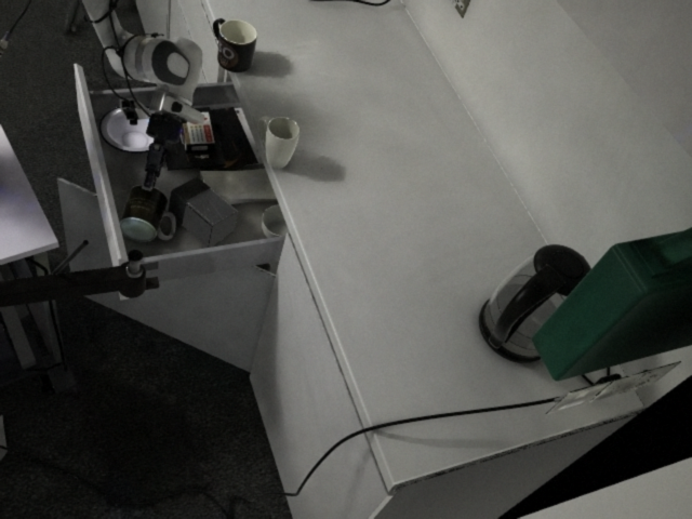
The distance between the lens and the point at <102, 260> is 196 cm.
Seen from the camera, the white mug at <280, 143> lies at a depth of 151 cm.
distance from the black mug at <243, 34> to the white mug at <280, 143> is roughly 41 cm
The straight-line distance between the point at <154, 515> and the point at <543, 444> is 113 cm.
The estimated depth of the black mug at <243, 34> from the camera is 175 cm.
Of the point at <118, 347> and the point at <510, 228>, nearest the camera position is the point at <510, 228>.
Along the camera's viewing axis, the point at <154, 515> is 195 cm out.
